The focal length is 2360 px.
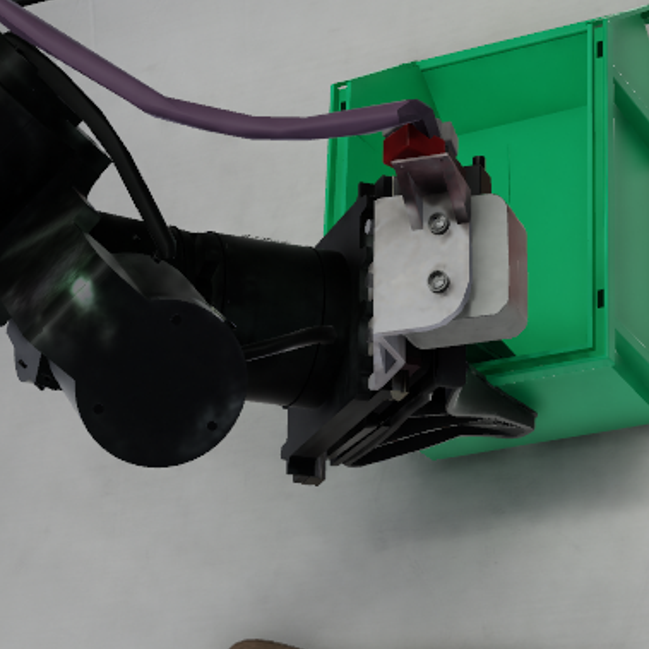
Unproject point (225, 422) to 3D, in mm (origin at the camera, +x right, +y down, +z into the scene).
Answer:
(-31, 31, 747)

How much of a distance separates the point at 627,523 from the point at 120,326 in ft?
0.861

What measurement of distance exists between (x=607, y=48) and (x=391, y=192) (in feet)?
0.425

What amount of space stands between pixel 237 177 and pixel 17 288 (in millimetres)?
333

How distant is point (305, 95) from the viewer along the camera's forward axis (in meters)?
1.077

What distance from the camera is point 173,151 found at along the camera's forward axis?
1103mm

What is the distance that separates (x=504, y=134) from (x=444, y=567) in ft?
0.634

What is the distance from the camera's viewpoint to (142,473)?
1032mm

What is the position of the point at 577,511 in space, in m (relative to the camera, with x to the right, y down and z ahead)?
(0.099, 0.073, 0.916)

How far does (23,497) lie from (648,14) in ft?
1.150

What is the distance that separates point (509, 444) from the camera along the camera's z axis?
94.0 cm

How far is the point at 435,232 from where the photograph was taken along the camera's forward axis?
750 mm

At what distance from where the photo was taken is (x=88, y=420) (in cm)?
73.3

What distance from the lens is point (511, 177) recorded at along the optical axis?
39.15 inches

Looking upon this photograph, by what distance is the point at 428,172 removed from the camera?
745 millimetres

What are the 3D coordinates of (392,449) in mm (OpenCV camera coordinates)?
(26, 47, 888)

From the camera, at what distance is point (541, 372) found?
86.0 centimetres
